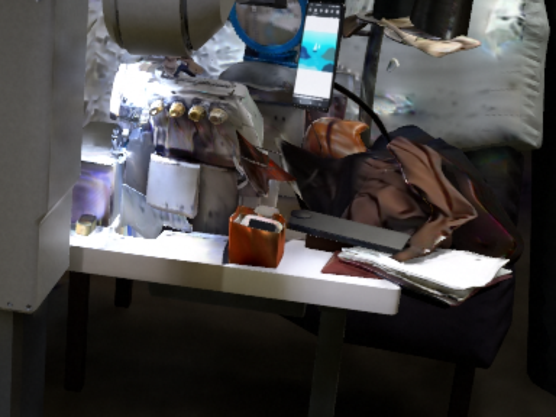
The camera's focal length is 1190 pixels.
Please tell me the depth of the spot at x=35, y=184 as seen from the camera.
1.35 m
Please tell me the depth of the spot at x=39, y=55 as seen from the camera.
1.30 m
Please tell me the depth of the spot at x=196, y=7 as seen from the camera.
1.03 m
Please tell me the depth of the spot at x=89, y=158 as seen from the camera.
1.66 m
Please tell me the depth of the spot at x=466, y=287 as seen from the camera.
1.53 m
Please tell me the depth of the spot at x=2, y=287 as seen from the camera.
1.40 m
